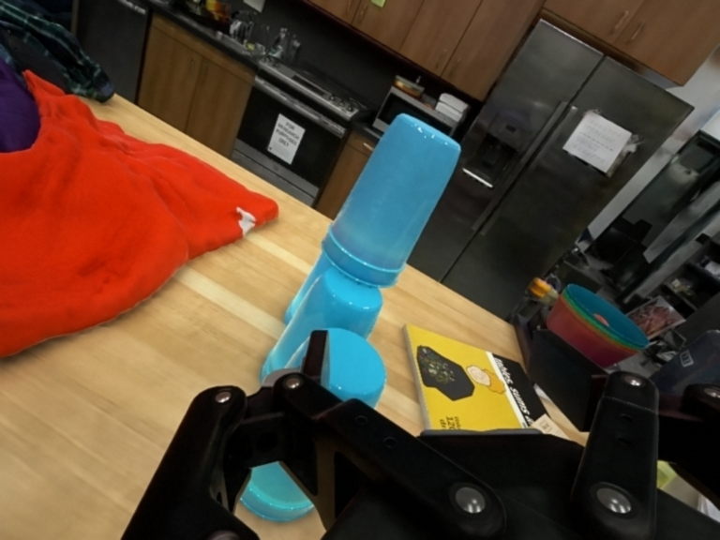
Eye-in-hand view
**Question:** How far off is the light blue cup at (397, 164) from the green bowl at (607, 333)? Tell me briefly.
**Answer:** It's about 40.5 cm.

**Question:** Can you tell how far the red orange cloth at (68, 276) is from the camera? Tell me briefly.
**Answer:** I'd estimate 28.1 cm.

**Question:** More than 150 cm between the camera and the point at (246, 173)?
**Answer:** no

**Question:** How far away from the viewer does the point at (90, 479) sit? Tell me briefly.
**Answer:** Close to 20.6 cm.

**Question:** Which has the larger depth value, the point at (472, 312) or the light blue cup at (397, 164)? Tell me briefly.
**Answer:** The point at (472, 312) is farther.

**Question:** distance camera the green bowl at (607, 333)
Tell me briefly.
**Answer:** About 46.8 cm.

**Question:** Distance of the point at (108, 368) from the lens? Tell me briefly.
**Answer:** Estimated at 26.0 cm.

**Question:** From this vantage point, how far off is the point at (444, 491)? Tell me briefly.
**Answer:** Estimated at 6.3 cm.

